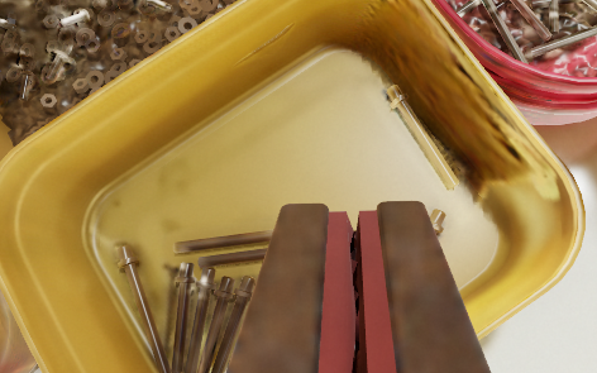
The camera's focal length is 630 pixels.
Taking 70 cm as the threshold, is the long bolt at (x=237, y=311) beyond it from the camera?
Options: Yes | No
No
the surface at (x=92, y=183) further from lens than the surface at (x=574, y=85)
Options: Yes | No
Yes
Pick the farther one: the surface at (x=558, y=201) or the surface at (x=113, y=259).
Options: the surface at (x=558, y=201) | the surface at (x=113, y=259)
the surface at (x=113, y=259)
Find the depth of the surface at (x=13, y=277).
Options: 15.6 cm | 24.9 cm
24.9 cm
